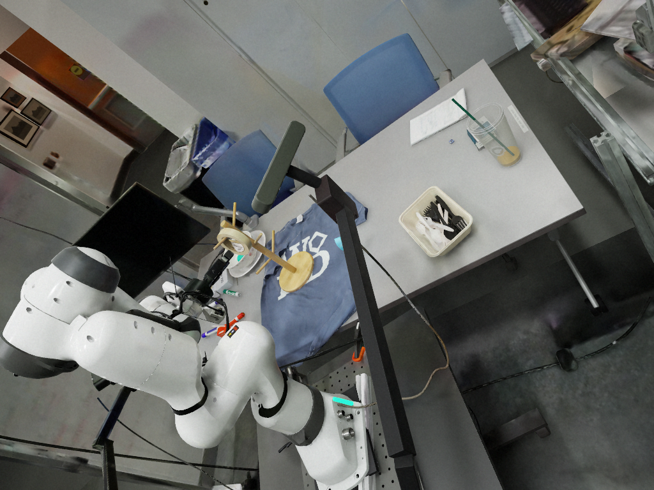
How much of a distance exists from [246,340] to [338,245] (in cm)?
58.8

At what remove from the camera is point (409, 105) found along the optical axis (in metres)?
1.856

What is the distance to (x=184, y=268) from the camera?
2856 mm

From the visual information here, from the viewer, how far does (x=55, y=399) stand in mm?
1883

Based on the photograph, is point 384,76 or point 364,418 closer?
point 364,418

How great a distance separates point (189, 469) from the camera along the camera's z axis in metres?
2.207

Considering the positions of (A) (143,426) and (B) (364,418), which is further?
(A) (143,426)

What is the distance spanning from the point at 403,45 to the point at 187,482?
87.66 inches

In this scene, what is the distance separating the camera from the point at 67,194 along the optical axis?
2387 mm

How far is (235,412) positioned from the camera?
826 millimetres

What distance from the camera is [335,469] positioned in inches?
36.59

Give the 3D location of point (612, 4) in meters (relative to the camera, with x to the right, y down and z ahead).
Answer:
(0.737, -0.621, 1.125)

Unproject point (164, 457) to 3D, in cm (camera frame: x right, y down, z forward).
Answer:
(-79.6, 104.3, 213.6)

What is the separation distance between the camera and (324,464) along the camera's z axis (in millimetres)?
933

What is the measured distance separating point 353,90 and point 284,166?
1.336 meters

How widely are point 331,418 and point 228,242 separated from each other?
2.305ft
